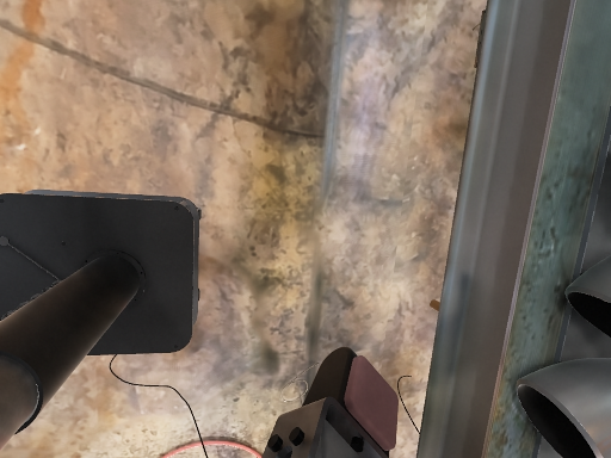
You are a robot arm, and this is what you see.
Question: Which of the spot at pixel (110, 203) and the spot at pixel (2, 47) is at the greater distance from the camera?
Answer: The spot at pixel (2, 47).

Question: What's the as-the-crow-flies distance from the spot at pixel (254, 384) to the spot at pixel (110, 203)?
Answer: Roughly 114.5 centimeters.

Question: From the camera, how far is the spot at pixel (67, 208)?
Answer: Roughly 102.8 centimeters.

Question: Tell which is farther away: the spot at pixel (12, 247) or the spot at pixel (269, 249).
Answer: The spot at pixel (269, 249).

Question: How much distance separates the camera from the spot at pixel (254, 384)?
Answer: Roughly 170.6 centimeters.

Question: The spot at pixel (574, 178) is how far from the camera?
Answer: Roughly 40.2 centimeters.

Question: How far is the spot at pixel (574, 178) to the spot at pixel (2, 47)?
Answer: Roughly 179.4 centimeters.

